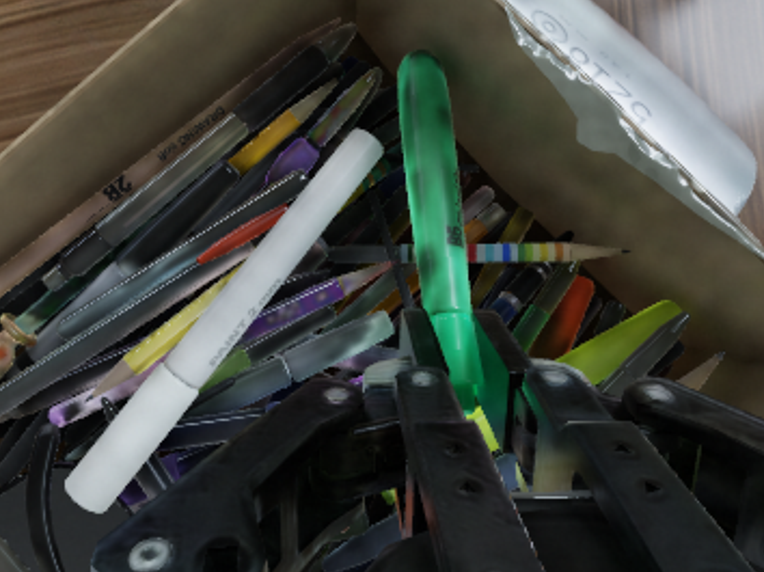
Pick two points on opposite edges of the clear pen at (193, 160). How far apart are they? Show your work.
True span ≈ 14.0 cm
Edge pixels: (47, 284), (355, 25)
Span in pixels = √((355 − 47)² + (284 − 25)²) = 402 px
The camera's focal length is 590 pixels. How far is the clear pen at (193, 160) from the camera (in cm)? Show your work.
Depth = focal length × true span / span in pixels = 590 × 14.0 / 402 = 20.5 cm
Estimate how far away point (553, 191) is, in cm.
21.9
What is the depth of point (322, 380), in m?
0.123
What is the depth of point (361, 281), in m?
0.193
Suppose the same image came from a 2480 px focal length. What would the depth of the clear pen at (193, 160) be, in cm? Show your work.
Depth = focal length × true span / span in pixels = 2480 × 14.0 / 402 = 86.4 cm
